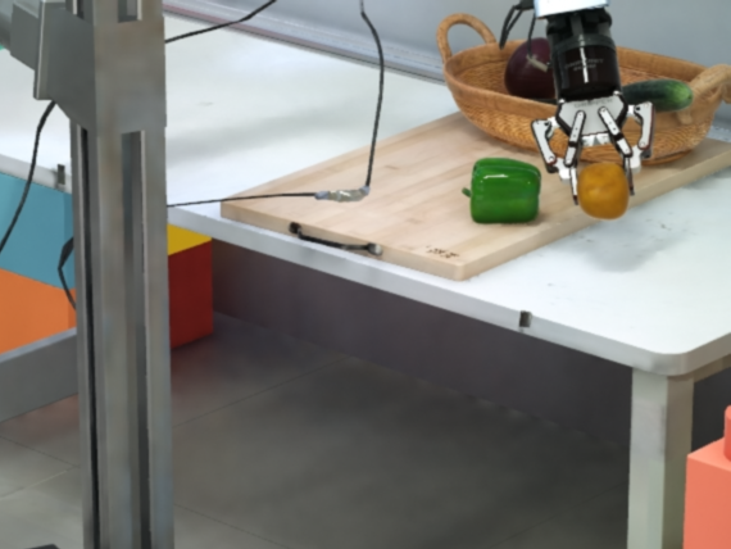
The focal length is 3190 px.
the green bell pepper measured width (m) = 0.1
